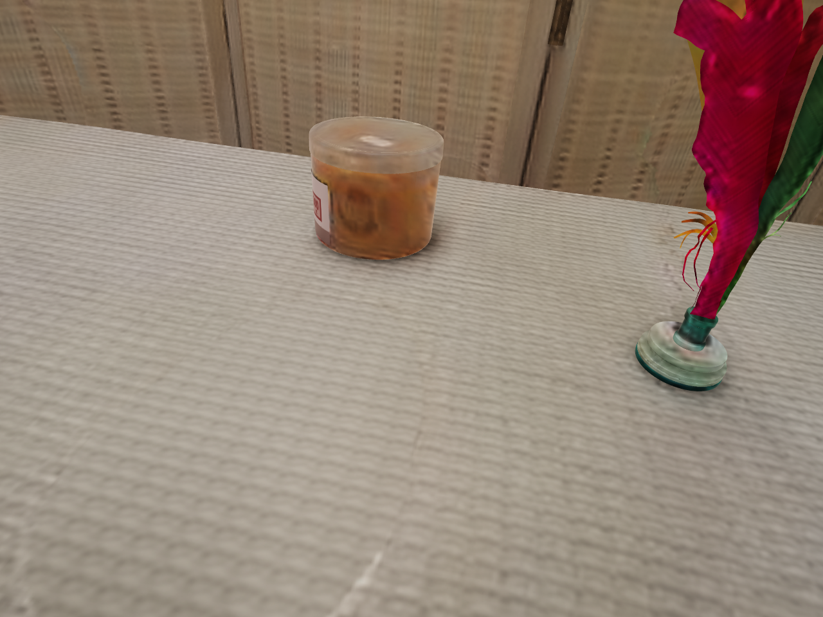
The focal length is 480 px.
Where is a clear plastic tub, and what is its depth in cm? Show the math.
Location: (374, 220)
Endpoints: (313, 205), (434, 212)
Apparent span = √((434 − 313)² + (212 − 205)²) = 121 px
True span ≈ 7.7 cm
Depth = focal length × true span ÷ apparent span = 480 × 7.7 ÷ 121 = 30.5 cm
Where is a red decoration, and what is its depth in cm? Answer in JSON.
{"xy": [756, 83], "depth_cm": 16.4}
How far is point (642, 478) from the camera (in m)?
0.183
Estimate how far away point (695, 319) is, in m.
0.223
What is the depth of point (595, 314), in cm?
27.3
